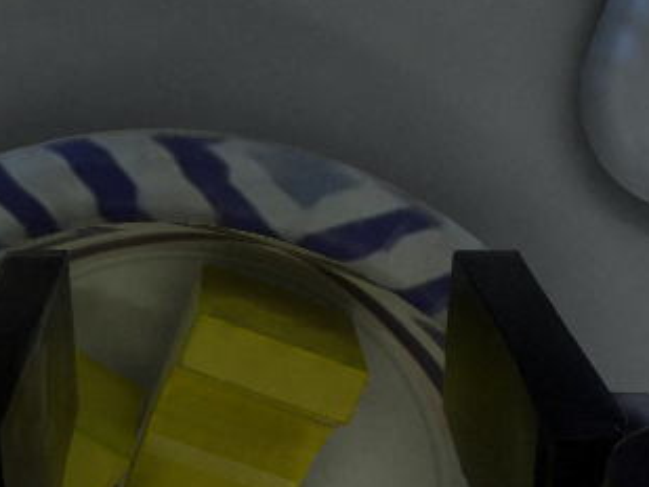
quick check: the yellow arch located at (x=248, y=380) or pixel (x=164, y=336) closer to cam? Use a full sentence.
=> Of the yellow arch located at (x=248, y=380) and pixel (x=164, y=336), the one in front from the camera's view is the yellow arch located at (x=248, y=380).
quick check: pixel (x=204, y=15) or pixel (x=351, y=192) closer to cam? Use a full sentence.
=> Of pixel (x=204, y=15) and pixel (x=351, y=192), the one in front from the camera's view is pixel (x=351, y=192).
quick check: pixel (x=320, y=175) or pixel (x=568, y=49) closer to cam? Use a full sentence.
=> Of pixel (x=320, y=175) and pixel (x=568, y=49), the one in front from the camera's view is pixel (x=320, y=175).
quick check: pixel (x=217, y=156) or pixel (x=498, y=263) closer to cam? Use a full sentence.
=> Of pixel (x=217, y=156) and pixel (x=498, y=263), the one in front from the camera's view is pixel (x=498, y=263).
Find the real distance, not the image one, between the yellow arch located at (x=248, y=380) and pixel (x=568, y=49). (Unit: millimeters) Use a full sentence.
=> The real-world distance between the yellow arch located at (x=248, y=380) and pixel (x=568, y=49) is approximately 82 mm.
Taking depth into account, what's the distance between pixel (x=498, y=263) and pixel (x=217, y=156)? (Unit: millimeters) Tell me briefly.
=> The distance of pixel (x=498, y=263) from pixel (x=217, y=156) is about 47 mm.
